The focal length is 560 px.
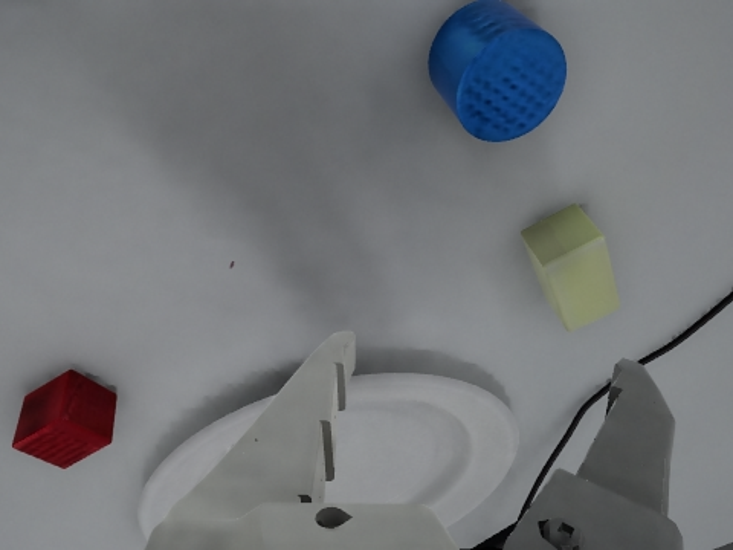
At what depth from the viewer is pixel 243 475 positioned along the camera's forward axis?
9.2cm

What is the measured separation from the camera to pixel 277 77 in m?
0.134

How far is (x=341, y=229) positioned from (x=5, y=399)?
0.407 ft

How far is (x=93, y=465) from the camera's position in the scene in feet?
0.720

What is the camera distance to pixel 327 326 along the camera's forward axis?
0.197 metres

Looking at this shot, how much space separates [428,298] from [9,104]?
0.133 meters

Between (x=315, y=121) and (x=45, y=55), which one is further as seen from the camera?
(x=315, y=121)

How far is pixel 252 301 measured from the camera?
0.593 ft

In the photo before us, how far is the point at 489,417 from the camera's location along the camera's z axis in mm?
240

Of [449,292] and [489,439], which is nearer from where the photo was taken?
[449,292]

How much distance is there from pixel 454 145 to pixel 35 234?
114 millimetres

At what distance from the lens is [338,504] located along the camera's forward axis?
7.4 centimetres

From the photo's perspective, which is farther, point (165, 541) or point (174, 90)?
point (174, 90)

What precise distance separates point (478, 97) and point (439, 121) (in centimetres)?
2.7

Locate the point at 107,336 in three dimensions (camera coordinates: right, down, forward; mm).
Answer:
(-81, 19, 177)

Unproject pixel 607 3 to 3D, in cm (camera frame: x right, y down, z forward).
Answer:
(6.0, -6.8, 14.0)

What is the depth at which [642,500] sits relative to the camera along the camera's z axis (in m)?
0.090
